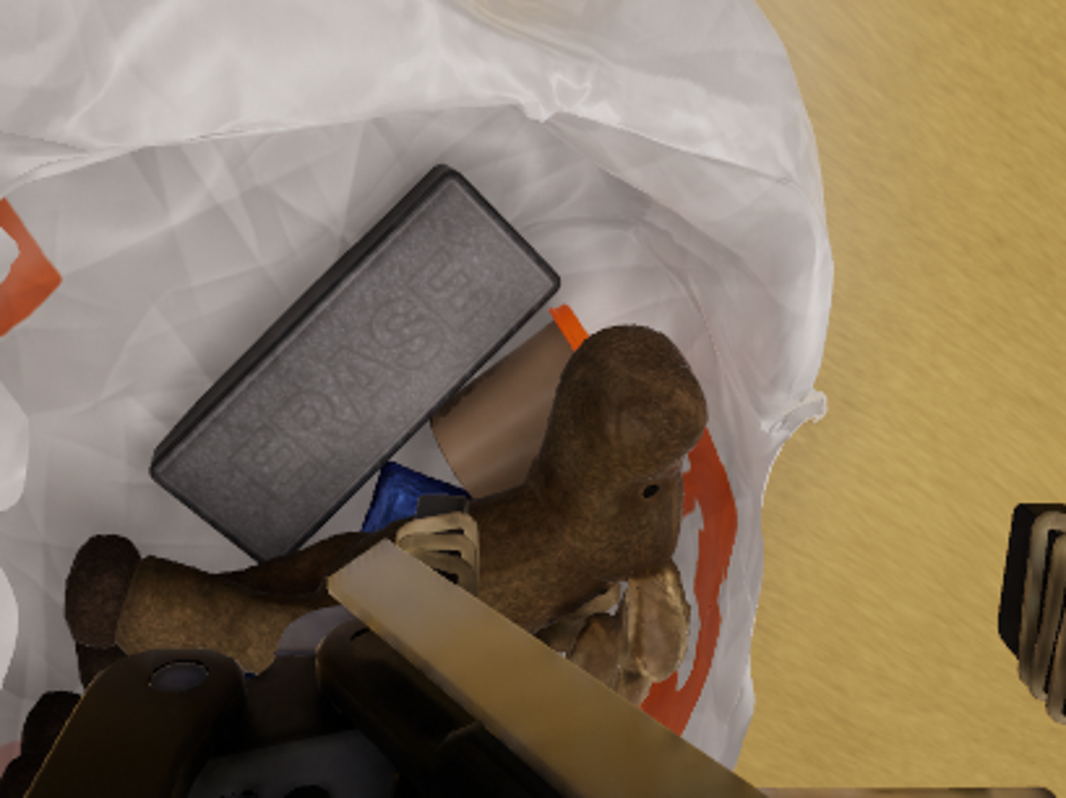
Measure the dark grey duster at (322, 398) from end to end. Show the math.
Real span ~ 12.3 cm
Edges: (203, 518), (502, 219)
Apparent span = sqrt((502 - 203)**2 + (518 - 219)**2) = 423 px
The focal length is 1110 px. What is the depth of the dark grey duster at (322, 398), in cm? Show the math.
Distance from the camera = focal length * real span / apparent span = 1110 * 12.3 / 423 = 32.3 cm
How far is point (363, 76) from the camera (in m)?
0.237
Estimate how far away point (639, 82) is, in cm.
25.7
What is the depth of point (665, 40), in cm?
26.4
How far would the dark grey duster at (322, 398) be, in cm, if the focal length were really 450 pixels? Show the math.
Distance from the camera = focal length * real span / apparent span = 450 * 12.3 / 423 = 13.1 cm
